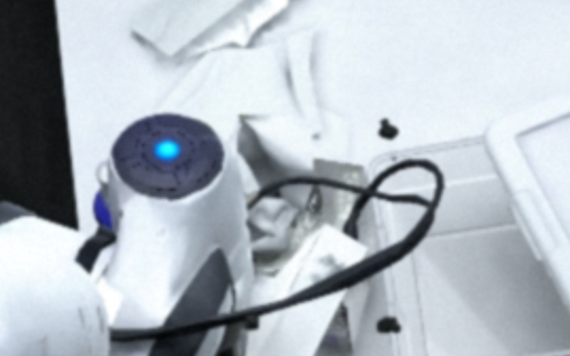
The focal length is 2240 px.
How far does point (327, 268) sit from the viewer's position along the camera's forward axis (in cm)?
153.2

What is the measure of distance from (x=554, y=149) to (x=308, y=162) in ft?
0.663

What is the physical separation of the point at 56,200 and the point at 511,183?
1.103 m

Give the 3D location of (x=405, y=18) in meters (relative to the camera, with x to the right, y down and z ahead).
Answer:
(0.109, -0.145, 2.032)

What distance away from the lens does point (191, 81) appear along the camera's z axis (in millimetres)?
2025

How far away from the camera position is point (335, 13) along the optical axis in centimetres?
204.5

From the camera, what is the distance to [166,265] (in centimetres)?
136.7

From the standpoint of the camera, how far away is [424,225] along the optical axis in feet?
4.705

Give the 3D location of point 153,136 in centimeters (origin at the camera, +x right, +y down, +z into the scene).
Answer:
(-8.1, -2.6, 138.6)

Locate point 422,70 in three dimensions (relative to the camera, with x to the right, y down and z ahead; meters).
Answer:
(0.122, -0.095, 2.005)

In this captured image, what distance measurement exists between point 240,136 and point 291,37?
0.893 feet

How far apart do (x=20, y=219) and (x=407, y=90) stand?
65.9 centimetres

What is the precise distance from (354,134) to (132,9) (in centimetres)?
25.3

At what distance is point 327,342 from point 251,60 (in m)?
0.287

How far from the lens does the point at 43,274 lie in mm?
1113

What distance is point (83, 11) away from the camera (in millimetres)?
2084

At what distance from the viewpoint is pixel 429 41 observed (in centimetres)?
201.8

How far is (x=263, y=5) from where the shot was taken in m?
2.045
